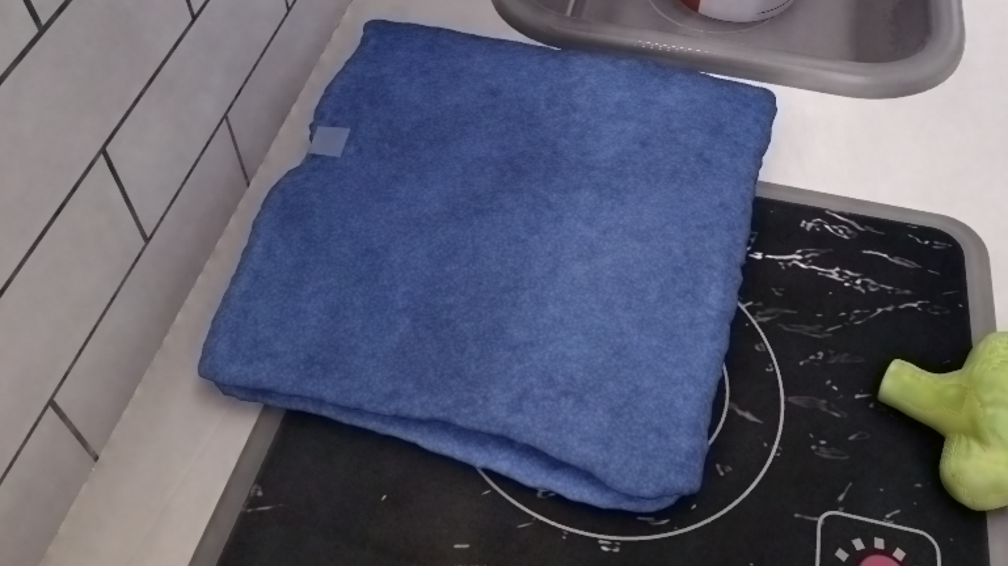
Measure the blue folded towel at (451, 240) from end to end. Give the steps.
True span ≈ 14.2 cm
Endpoints: (266, 195), (736, 311)
Span in pixels = √((736 - 266)² + (311 - 195)²) = 484 px
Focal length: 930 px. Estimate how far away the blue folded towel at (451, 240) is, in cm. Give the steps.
Depth = focal length × true span / span in pixels = 930 × 14.2 / 484 = 27.3 cm
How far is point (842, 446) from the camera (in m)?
0.243
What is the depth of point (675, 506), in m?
0.234
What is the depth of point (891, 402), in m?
0.243
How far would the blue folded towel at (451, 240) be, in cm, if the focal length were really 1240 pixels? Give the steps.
Depth = focal length × true span / span in pixels = 1240 × 14.2 / 484 = 36.4 cm
